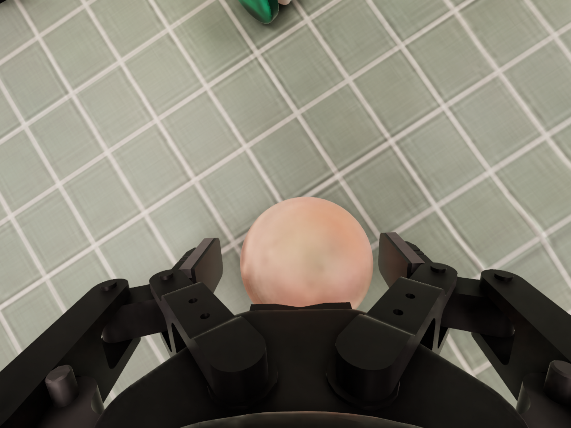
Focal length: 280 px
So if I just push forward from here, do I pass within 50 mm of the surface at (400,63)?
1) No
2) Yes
1)
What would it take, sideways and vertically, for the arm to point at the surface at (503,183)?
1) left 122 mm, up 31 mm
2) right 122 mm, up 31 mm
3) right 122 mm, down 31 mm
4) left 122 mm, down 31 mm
2)
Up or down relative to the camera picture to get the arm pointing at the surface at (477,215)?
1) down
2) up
2)
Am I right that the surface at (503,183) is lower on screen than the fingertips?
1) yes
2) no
2)
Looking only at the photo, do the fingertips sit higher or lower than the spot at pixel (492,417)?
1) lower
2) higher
2)
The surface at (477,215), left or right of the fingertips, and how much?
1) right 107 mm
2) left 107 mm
1)
